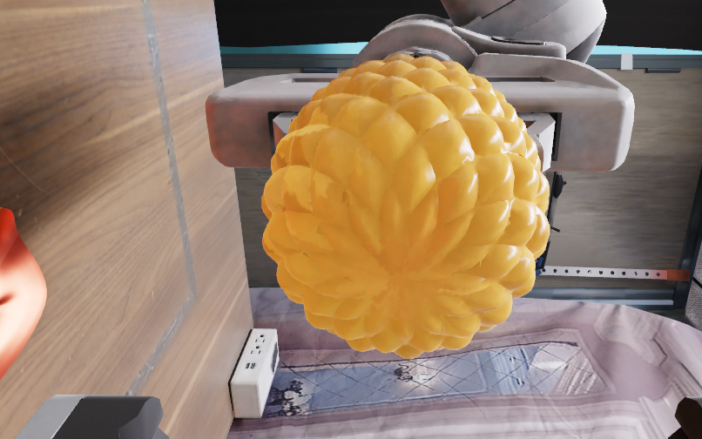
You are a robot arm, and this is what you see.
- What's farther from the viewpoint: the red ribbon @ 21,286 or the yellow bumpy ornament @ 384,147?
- The red ribbon.
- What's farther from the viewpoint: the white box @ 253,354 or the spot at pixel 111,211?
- The white box @ 253,354.
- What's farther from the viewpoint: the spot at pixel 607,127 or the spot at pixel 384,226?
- The spot at pixel 607,127.
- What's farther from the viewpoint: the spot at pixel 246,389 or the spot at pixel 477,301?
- The spot at pixel 246,389.
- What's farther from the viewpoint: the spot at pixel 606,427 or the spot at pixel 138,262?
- The spot at pixel 606,427.
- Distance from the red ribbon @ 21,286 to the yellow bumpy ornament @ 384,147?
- Roughly 339 millimetres.
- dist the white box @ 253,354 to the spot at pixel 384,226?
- Roughly 809 millimetres.
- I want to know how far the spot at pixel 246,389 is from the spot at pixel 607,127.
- Roughly 730 millimetres.
